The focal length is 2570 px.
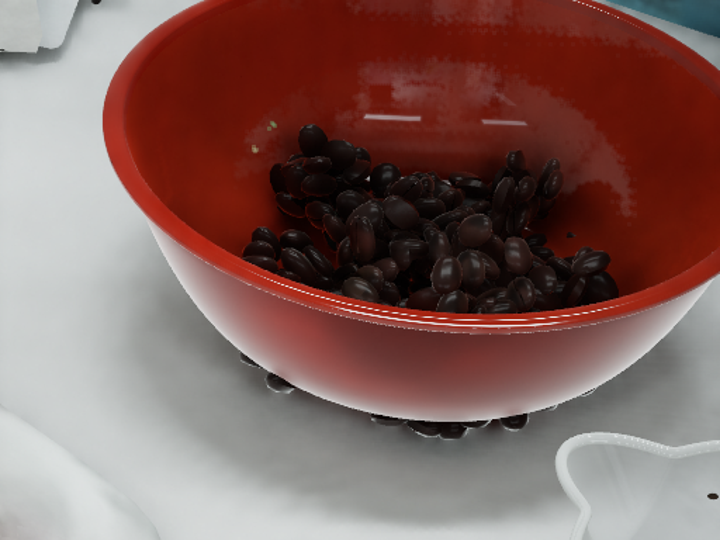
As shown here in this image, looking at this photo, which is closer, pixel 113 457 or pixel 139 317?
pixel 113 457

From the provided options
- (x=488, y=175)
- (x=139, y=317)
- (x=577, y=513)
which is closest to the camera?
(x=577, y=513)

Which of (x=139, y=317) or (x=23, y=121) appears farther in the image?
(x=23, y=121)

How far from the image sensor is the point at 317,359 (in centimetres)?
57.9

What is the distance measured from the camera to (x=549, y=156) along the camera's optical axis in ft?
2.243

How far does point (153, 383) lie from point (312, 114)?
0.099m

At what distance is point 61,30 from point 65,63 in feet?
0.034

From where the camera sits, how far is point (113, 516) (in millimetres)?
570

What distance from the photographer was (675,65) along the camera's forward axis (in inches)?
25.93

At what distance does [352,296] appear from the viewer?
0.624 meters

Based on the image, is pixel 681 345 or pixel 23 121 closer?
pixel 681 345

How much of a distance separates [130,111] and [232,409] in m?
0.076

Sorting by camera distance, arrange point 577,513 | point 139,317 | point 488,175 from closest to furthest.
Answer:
point 577,513
point 139,317
point 488,175

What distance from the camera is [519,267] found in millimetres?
625

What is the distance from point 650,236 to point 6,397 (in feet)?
0.555

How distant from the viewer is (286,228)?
66.8 centimetres

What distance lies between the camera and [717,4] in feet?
2.557

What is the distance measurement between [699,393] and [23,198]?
187 millimetres

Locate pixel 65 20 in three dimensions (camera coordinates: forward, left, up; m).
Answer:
(0.748, 0.086, 0.073)

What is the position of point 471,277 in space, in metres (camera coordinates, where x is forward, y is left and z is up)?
(0.620, -0.027, -0.002)

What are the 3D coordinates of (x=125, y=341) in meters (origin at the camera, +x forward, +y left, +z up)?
(0.636, 0.058, -0.018)

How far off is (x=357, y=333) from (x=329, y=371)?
0.070 feet

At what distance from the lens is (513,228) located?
656 mm
